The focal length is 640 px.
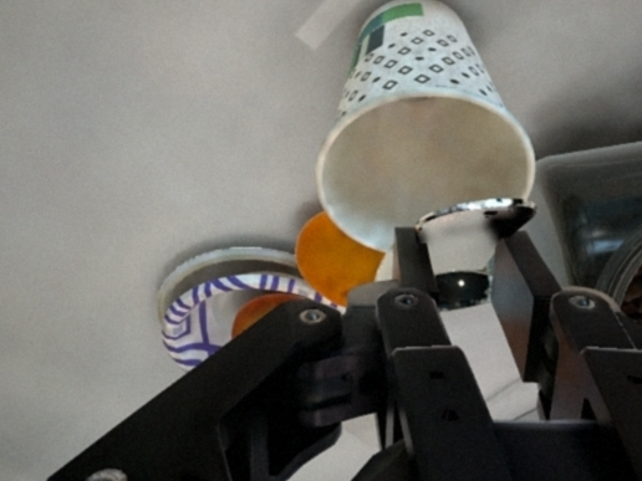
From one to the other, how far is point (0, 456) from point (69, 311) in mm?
288

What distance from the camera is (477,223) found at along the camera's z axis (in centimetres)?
14.5

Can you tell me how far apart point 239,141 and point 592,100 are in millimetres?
210

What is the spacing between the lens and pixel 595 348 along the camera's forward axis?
0.333 feet

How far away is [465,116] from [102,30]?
200 mm

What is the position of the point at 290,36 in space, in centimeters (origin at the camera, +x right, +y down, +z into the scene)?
(-1.6, -11.0, 33.8)

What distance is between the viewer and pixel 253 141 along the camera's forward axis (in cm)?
39.0

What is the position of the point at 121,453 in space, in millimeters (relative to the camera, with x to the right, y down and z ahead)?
(-26, 28, 88)

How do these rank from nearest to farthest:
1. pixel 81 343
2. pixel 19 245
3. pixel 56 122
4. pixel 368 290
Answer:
pixel 368 290, pixel 56 122, pixel 19 245, pixel 81 343

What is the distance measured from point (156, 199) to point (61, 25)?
0.13 metres

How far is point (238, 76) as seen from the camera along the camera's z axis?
358 millimetres

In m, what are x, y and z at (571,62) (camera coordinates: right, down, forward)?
(0.138, -0.098, 0.335)

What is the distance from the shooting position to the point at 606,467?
0.285 feet

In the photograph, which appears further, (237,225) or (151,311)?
(151,311)

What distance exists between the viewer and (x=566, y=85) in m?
0.34

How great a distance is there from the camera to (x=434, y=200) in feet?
1.00

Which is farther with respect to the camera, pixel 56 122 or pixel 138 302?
pixel 138 302

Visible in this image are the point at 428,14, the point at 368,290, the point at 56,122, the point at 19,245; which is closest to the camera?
the point at 368,290

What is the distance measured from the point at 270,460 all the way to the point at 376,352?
0.088 feet

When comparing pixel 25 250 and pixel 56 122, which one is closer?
pixel 56 122

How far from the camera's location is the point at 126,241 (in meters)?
0.46

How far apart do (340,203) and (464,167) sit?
70mm

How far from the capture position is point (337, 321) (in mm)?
118
